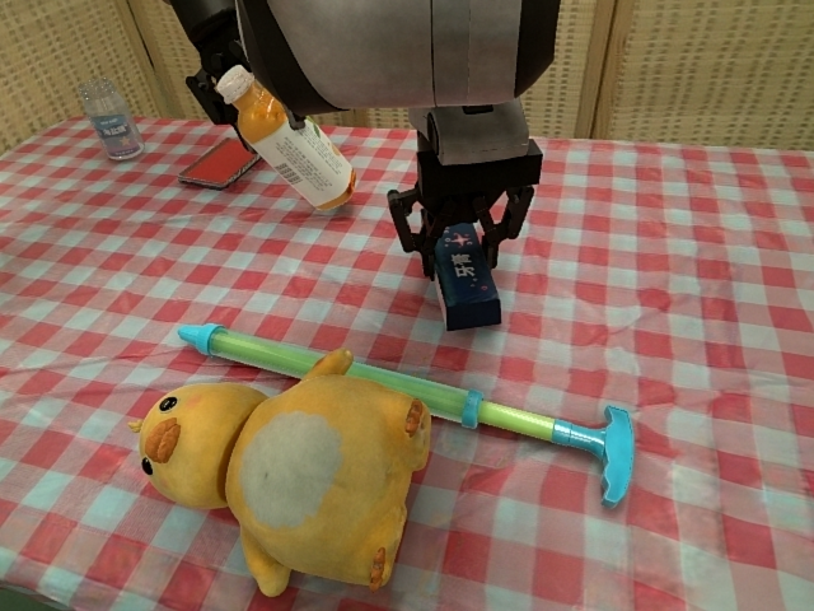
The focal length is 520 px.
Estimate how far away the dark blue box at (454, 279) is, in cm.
51.1
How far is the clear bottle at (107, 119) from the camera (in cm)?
74.8
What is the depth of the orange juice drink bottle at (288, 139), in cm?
56.1
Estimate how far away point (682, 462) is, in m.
0.392
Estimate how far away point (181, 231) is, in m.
0.662
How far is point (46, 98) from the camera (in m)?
0.948
